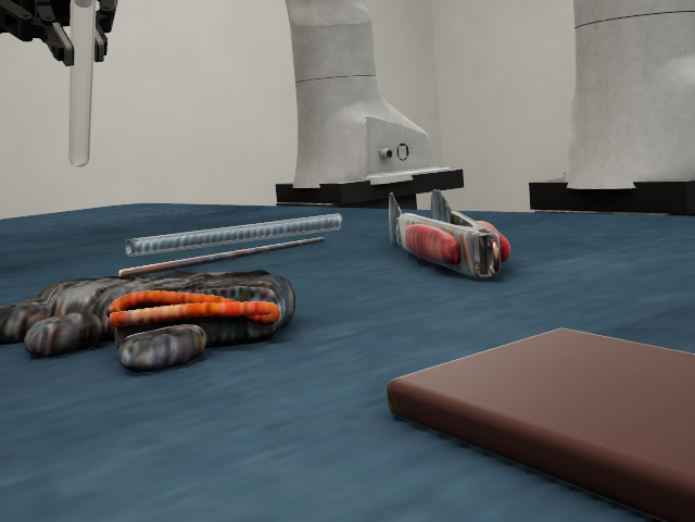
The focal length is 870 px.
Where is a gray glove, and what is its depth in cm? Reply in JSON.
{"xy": [203, 303], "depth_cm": 35.1}
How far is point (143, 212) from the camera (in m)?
1.235
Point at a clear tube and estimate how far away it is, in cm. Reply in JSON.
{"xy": [85, 76], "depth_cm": 79.0}
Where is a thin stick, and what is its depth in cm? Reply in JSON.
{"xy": [165, 266], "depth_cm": 59.3}
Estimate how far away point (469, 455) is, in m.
0.216
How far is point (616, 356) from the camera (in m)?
0.253
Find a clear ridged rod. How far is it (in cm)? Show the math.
Position in the image: (144, 243)
Opposite edges: (125, 248), (343, 220)
Apparent size = sqrt((343 - 125)^2 + (248 - 220)^2) = 220 px
Real size: about 18.7 cm
Distance from the camera = focal length * real size / apparent size = 870 * 18.7 / 220 = 74.0 cm
